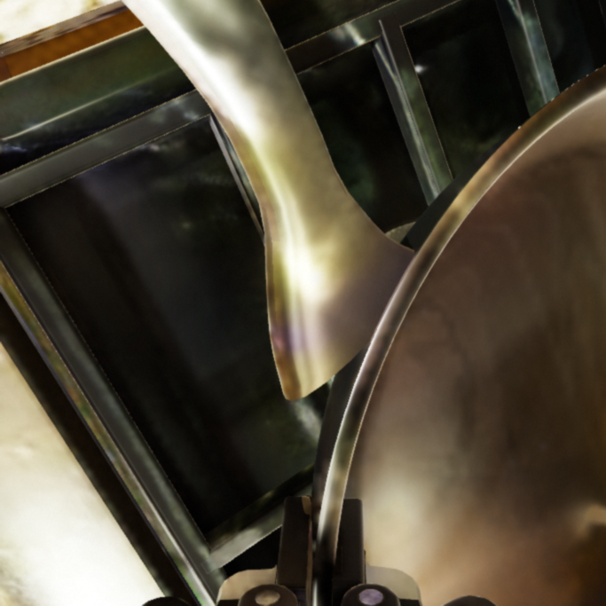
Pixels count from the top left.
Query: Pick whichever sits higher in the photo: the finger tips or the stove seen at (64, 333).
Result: the stove seen at (64, 333)
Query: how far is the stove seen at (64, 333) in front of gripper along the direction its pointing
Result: 22 mm
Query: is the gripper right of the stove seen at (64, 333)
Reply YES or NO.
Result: YES
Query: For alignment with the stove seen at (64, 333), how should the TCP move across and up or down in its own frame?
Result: left 76 mm, up 50 mm
